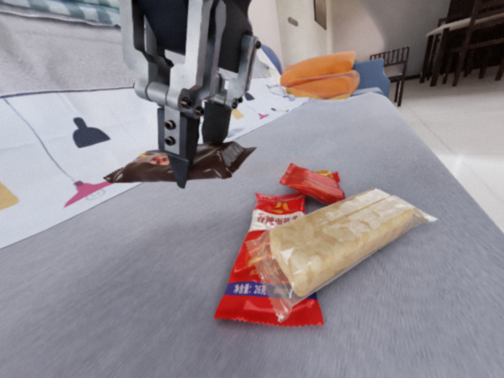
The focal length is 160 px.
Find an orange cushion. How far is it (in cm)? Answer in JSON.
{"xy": [296, 87], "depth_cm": 102.7}
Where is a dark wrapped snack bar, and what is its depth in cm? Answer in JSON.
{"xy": [222, 158], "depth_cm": 12.1}
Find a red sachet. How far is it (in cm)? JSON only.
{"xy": [309, 182], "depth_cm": 18.2}
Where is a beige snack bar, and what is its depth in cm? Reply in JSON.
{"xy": [299, 253], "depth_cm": 9.6}
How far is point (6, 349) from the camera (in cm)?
10.8
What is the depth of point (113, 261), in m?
0.158
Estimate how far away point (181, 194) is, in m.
0.252
